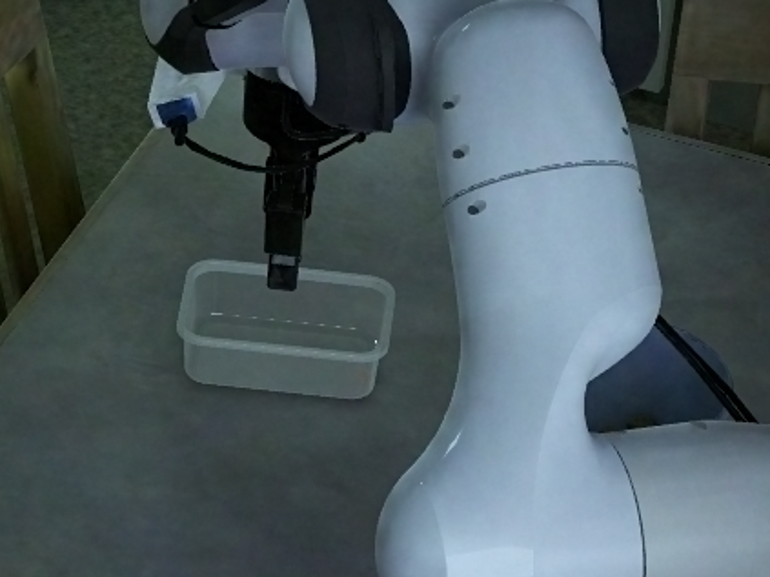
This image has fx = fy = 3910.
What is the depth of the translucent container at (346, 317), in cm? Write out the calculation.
Actual size ≈ 15.3 cm
Edge pixels: (178, 317), (389, 340)
Apparent size = sqrt((389 - 178)^2 + (340 - 317)^2) = 212 px
Distance = focal length * actual size / apparent size = 3910 * 15.3 / 212 = 282.2 cm
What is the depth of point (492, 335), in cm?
211.0
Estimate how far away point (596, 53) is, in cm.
215.5
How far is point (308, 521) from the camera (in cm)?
271.4
